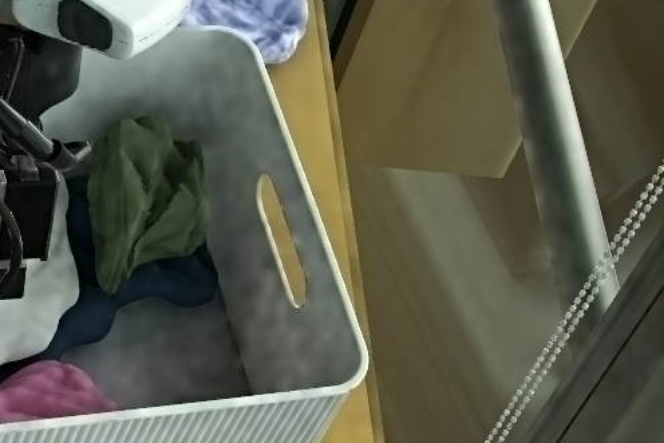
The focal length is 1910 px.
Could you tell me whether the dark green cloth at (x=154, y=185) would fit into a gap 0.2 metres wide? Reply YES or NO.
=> YES
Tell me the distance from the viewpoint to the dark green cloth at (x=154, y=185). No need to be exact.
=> 1.3 metres
